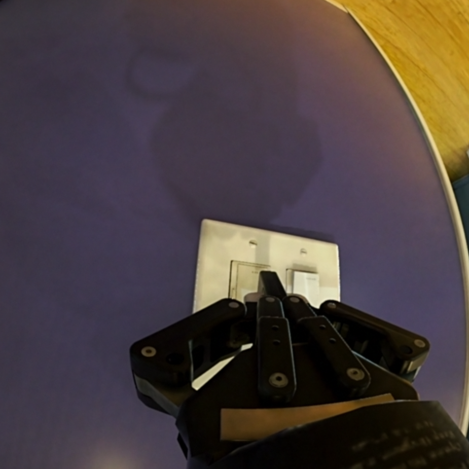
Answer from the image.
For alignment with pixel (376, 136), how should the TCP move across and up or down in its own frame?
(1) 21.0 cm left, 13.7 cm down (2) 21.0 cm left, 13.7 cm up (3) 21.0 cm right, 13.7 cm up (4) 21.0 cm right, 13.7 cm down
(3)
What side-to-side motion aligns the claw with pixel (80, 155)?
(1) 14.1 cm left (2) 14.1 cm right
(1)
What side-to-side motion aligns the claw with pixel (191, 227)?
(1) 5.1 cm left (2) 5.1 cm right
(1)
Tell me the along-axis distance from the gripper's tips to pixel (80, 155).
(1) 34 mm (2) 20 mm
(1)
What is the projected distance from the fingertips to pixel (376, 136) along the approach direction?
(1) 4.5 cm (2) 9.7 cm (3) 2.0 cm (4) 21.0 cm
(4)
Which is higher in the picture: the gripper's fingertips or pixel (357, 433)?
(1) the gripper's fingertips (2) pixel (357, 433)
(1)
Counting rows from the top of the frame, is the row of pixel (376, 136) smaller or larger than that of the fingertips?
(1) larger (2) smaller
(2)
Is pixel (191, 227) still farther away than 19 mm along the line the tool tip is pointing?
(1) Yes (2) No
(1)
